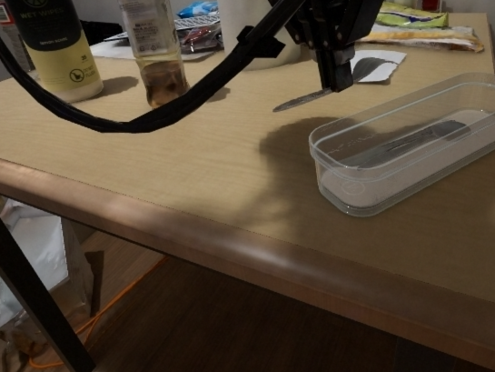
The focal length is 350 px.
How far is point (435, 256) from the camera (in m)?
0.250
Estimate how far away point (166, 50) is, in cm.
47.4
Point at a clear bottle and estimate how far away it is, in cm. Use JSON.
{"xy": [154, 55], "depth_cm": 47.5}
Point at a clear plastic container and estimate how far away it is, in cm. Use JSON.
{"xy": [473, 98], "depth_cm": 41.3}
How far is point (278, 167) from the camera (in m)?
0.363
